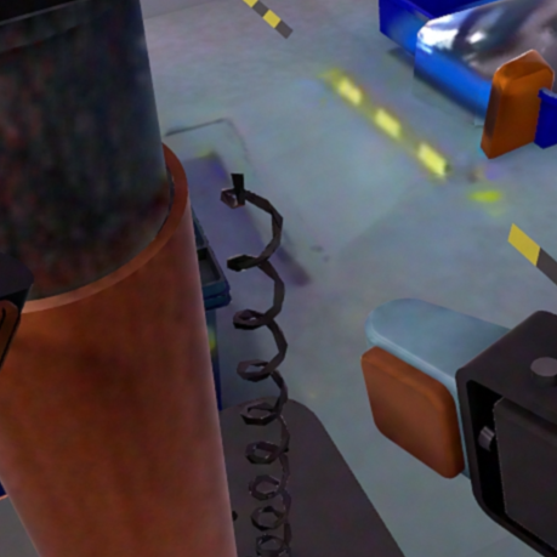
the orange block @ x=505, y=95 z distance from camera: 64.9 inches
